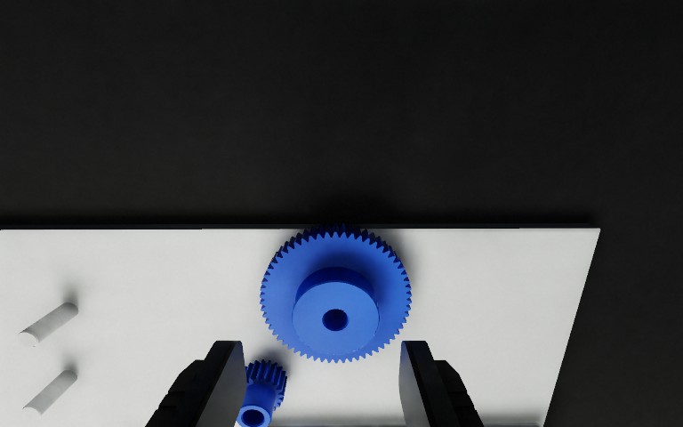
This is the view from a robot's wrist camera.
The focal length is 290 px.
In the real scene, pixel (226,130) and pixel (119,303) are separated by 3.6 inches, point to point.
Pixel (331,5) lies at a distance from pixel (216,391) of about 4.9 inches.
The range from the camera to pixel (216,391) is 2.9 inches.
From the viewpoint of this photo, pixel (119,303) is 5.1 inches away.
